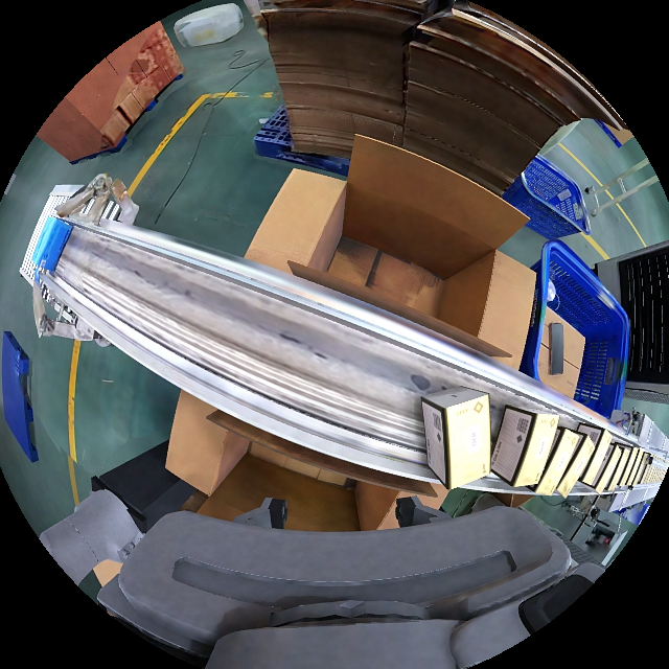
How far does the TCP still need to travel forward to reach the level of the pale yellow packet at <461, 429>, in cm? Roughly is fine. 11 cm
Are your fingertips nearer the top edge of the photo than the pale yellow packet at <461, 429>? no
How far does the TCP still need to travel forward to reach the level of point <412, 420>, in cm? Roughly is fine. 19 cm
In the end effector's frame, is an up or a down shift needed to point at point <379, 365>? up
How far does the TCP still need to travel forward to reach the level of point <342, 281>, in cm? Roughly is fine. 14 cm
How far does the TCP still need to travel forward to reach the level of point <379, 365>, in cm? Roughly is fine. 18 cm
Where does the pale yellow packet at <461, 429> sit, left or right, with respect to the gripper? right
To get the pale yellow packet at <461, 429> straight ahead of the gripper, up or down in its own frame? up
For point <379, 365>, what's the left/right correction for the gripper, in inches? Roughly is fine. 2 in right
